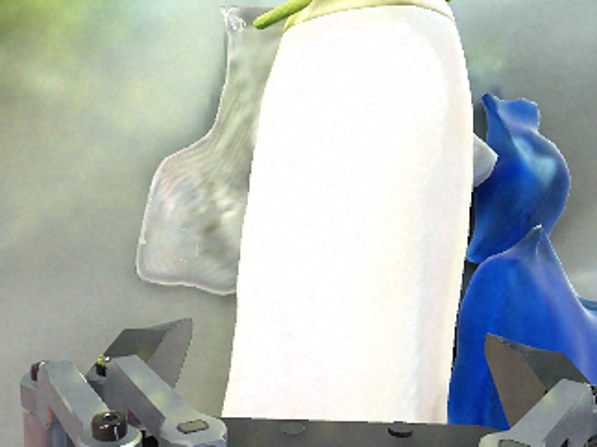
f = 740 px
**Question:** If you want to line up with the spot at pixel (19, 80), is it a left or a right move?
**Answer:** Left.

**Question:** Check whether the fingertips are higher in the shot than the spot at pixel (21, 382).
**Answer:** Yes.

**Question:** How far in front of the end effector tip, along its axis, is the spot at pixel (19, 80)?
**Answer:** 3.8 centimeters.

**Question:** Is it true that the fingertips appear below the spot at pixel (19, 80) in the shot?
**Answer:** Yes.

